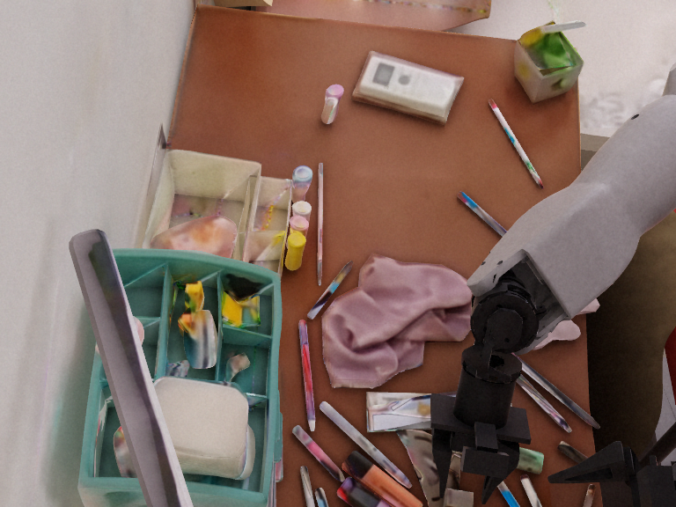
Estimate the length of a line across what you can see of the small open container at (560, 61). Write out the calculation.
Actual size ≈ 10.6 cm
Edges: (551, 21), (551, 98)
Size in the image = 98 − 21 = 77 px
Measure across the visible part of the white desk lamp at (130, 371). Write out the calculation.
Actual size ≈ 3.2 cm
Edges: (106, 379), (147, 366)
Size in the image = √((147 − 106)² + (379 − 366)²) = 43 px
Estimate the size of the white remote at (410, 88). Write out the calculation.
Actual size ≈ 13.2 cm
Edges: (360, 74), (454, 101)
Size in the image = √((454 − 360)² + (101 − 74)²) = 98 px
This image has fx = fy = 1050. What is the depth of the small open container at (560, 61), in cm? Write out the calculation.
Depth = focal length × actual size ÷ size in the image = 1050 × 10.6 ÷ 77 = 144.5 cm
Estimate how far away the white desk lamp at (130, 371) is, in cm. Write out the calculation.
Depth = focal length × actual size ÷ size in the image = 1050 × 3.2 ÷ 43 = 78.1 cm
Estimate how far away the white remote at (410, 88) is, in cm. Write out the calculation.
Depth = focal length × actual size ÷ size in the image = 1050 × 13.2 ÷ 98 = 141.4 cm
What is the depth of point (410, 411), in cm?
120.0
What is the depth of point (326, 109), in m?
1.367
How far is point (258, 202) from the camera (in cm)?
132.5
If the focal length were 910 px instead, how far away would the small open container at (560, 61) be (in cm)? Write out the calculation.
Depth = focal length × actual size ÷ size in the image = 910 × 10.6 ÷ 77 = 125.3 cm
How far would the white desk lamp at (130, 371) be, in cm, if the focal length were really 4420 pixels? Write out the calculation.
Depth = focal length × actual size ÷ size in the image = 4420 × 3.2 ÷ 43 = 328.9 cm
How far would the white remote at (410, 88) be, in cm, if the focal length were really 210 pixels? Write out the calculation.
Depth = focal length × actual size ÷ size in the image = 210 × 13.2 ÷ 98 = 28.3 cm
